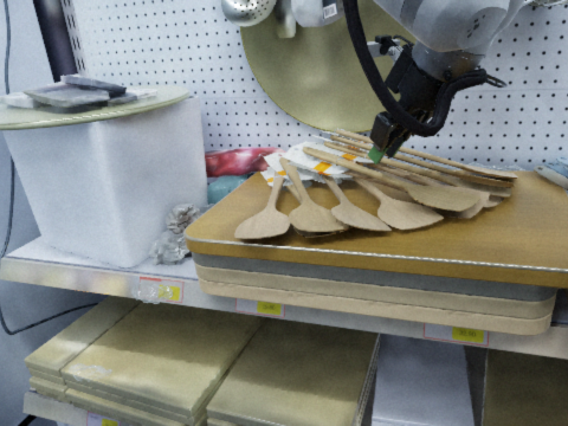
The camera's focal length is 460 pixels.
[request] I want to know how far the flat board located at (218,273) is from the spot at (193,124). Tell me briefly.
[reply] Roughly 35.8 centimetres.
[request] depth of the flat board located at (218,273)
Tell me briefly.
[reply] Around 74.4 centimetres.
[request] From this vantage point, how far off is the spot at (446,406)? Tell me briefly.
[reply] 85.5 centimetres, roughly.
[request] How far from the camera would you say the spot at (349,176) is? Answer in a sentence.
[reply] That's 85.4 centimetres.
